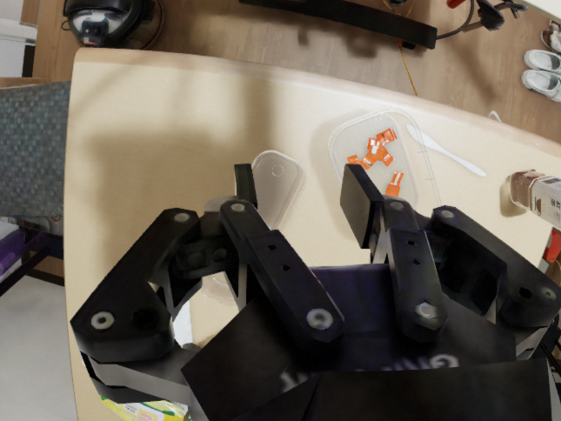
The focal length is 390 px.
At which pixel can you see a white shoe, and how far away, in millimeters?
(544, 81), 1200 millimeters

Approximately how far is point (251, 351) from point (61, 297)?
1.601 m

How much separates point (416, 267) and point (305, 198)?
1.666 ft

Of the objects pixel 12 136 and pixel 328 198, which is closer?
pixel 328 198

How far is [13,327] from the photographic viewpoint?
1111mm

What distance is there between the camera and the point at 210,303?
2.166 feet

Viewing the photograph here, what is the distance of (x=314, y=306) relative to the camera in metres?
0.082

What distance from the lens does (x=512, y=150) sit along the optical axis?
0.569 metres

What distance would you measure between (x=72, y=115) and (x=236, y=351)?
628 mm

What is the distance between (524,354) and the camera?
10.0 centimetres

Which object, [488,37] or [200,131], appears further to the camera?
[488,37]

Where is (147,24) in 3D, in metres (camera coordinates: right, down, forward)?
(-0.418, -0.608, 1.101)

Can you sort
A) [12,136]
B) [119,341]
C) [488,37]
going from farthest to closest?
[488,37], [12,136], [119,341]

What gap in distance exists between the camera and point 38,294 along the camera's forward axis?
134.7cm

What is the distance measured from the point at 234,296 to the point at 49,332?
1.367m

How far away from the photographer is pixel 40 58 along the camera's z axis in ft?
4.100

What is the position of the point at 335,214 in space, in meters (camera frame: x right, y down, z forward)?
(0.087, 0.006, 0.609)

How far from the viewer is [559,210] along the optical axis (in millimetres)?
438
